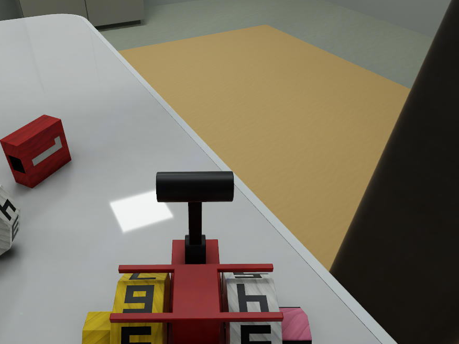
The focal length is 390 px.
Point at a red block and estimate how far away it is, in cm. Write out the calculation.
Pixel: (30, 147)
Opposite edges: (10, 167), (65, 135)
Span in the image = √((65 - 10)² + (167 - 135)²) = 64 px
Real span ≈ 5.2 cm
Distance = focal length × real span / span in the image = 390 × 5.2 / 64 = 31.7 cm
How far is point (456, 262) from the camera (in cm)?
39.0
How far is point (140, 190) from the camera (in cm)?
31.7
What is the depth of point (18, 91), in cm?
46.0
